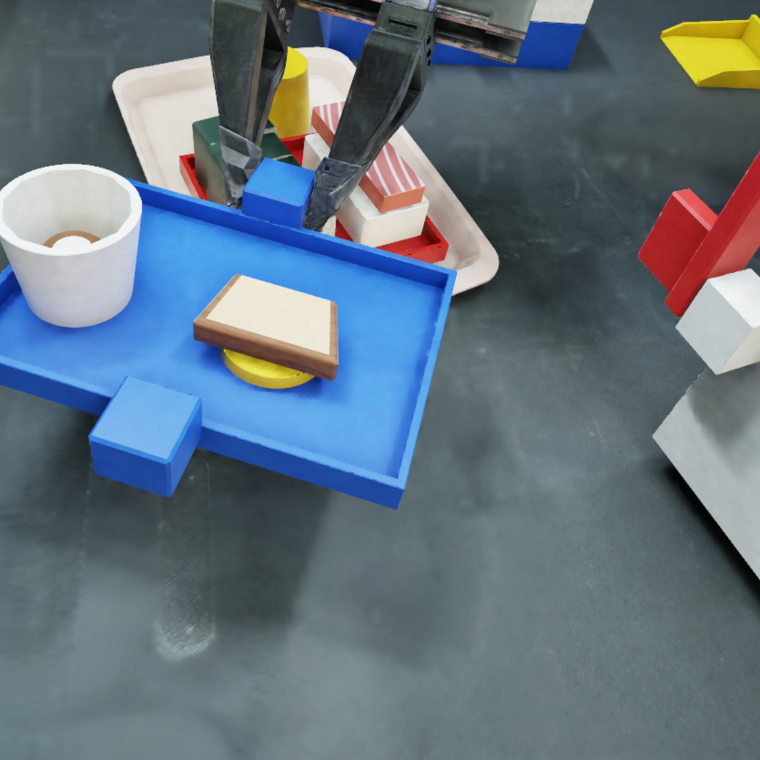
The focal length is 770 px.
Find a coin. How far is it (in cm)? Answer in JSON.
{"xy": [281, 379], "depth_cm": 25.1}
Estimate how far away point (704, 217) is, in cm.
25.0
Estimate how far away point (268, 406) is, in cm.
24.9
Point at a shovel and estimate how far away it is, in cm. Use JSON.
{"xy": [713, 52], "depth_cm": 57.9}
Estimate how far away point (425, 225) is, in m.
0.395
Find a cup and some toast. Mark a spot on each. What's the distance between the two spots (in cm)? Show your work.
Cup: pixel (26, 221), depth ≈ 26.0 cm
Toast: pixel (233, 319), depth ≈ 25.3 cm
Gap in the image plane ≈ 7.8 cm
Depth gap = 26.0 - 25.3 = 0.7 cm
Straight-line distance = sqrt(gap in the image plane^2 + depth gap^2) = sqrt(7.8^2 + 0.7^2) = 7.8 cm
